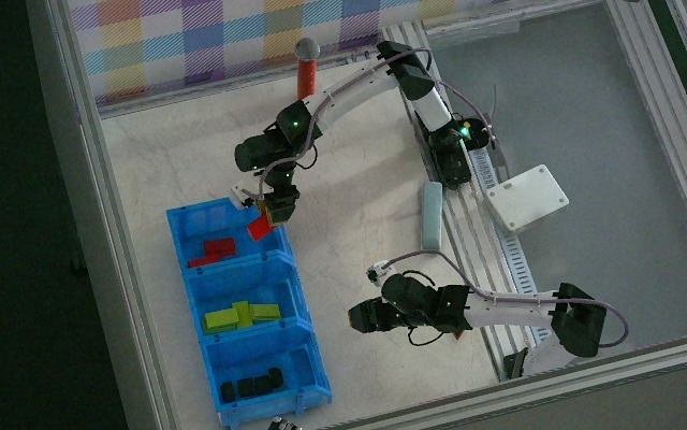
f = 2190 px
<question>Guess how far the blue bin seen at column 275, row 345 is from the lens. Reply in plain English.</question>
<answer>Maybe 14.4 feet.</answer>
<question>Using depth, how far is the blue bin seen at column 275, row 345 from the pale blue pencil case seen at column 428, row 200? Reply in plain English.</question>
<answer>I get 1.5 feet.</answer>
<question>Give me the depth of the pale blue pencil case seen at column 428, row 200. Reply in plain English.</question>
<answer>About 15.0 feet.</answer>
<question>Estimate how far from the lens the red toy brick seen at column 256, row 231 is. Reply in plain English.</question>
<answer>Maybe 14.4 feet.</answer>
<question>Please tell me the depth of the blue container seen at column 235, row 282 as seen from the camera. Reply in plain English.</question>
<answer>Maybe 14.6 feet.</answer>
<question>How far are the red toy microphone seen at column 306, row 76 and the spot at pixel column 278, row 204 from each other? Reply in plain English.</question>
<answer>approx 1.2 feet</answer>
